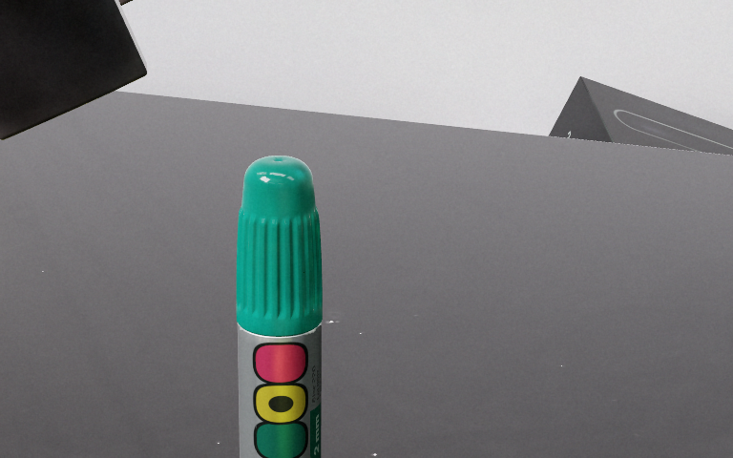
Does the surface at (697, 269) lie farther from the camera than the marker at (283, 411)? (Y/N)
Y
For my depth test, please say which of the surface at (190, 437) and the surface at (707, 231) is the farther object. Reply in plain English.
My answer is the surface at (707, 231).
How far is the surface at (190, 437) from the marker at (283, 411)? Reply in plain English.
They're about 0.140 m apart.
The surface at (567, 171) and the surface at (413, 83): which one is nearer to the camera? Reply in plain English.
The surface at (567, 171), by the look of it.
